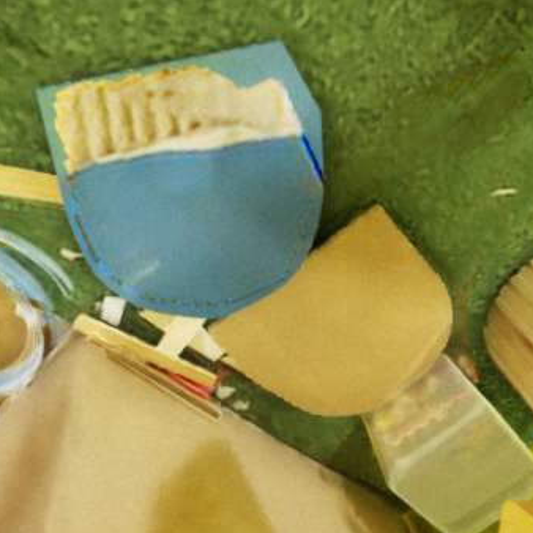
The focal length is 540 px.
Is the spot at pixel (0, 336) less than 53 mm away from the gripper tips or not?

No

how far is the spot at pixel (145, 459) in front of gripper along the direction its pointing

61 mm

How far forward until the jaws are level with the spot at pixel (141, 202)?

84 mm

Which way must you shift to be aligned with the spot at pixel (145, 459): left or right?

Left

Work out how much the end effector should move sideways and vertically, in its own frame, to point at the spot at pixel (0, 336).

77 mm to the left, 17 mm down

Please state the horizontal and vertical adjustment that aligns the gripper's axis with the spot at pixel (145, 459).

23 mm to the left, 37 mm down

